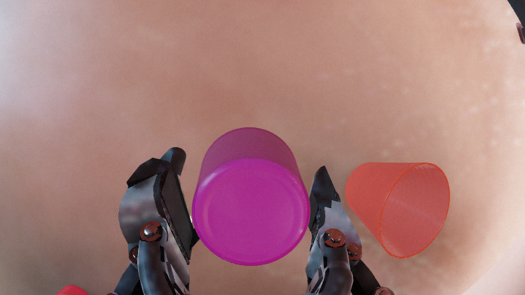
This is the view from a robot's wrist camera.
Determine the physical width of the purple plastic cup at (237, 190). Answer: To fit around the purple plastic cup at (237, 190), the fingers should spread 5.3 centimetres.
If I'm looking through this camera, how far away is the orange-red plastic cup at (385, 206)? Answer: The camera sees the orange-red plastic cup at (385, 206) at a depth of 22.4 centimetres.
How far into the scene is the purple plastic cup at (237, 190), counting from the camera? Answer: The distance between the camera and the purple plastic cup at (237, 190) comes out to 10.1 centimetres.
